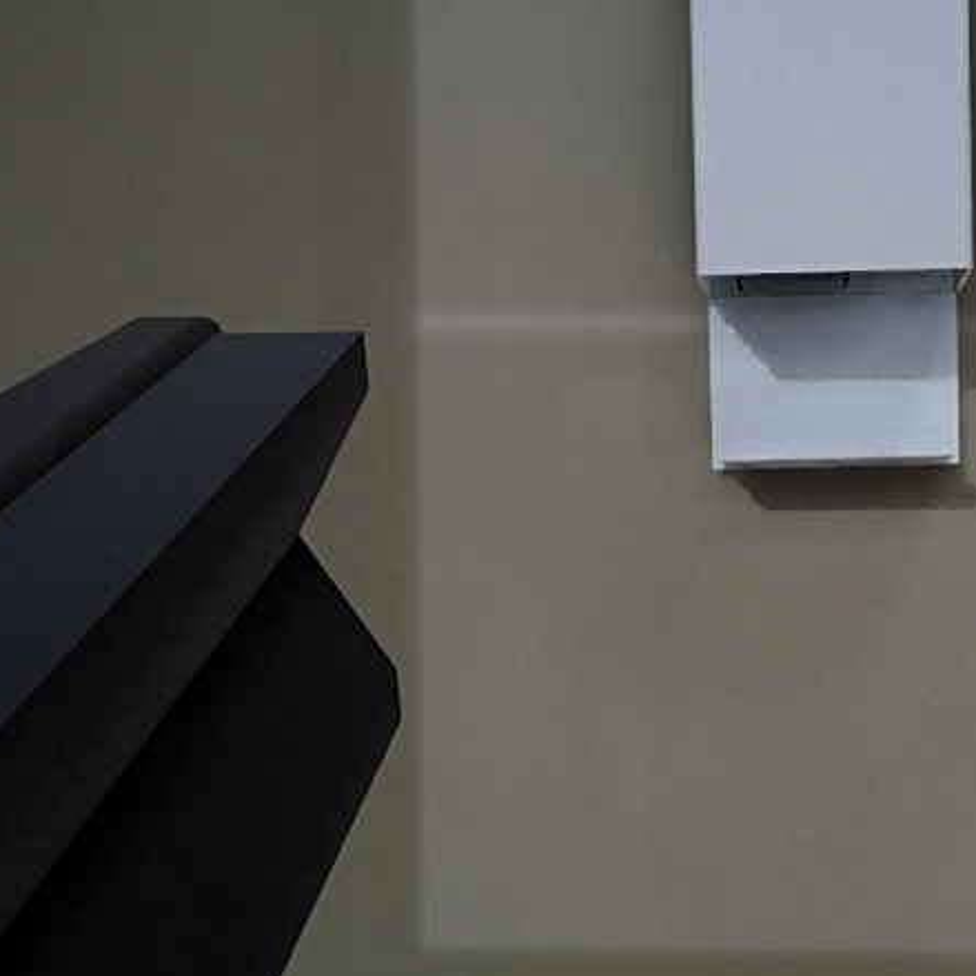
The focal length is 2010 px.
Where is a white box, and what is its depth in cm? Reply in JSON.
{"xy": [859, 189], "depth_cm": 21.4}
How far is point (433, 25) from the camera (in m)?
0.235
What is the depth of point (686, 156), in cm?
23.6
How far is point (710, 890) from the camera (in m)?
0.243
